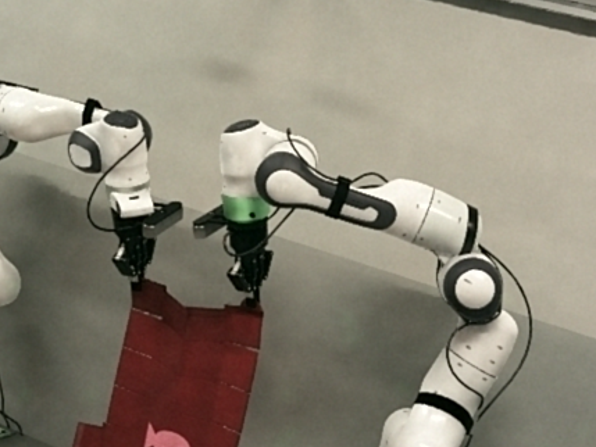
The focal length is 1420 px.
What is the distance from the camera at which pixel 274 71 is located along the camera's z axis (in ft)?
9.856

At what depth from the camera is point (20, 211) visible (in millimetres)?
3259

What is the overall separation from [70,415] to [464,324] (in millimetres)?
1068

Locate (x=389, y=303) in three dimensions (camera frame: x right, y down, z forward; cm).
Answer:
(18.6, 16.3, 291.4)

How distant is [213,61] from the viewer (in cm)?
306.0

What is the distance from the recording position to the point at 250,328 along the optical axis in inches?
108.20

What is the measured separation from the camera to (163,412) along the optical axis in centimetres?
285.0

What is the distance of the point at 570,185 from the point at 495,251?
19.6 centimetres

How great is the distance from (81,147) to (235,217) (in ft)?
1.188

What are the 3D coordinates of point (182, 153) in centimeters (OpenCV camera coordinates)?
(-25.2, -15.3, 309.2)

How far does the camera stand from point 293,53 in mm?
2986

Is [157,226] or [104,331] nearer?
[157,226]

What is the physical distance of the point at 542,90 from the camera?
278.6 centimetres

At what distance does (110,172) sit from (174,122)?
15.08 inches

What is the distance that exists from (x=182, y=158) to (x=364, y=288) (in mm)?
501

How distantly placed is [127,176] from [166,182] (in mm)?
371

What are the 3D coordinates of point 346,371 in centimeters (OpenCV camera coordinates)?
(10.0, 30.6, 295.2)

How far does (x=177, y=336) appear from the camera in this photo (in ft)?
9.271

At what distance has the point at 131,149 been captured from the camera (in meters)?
2.690
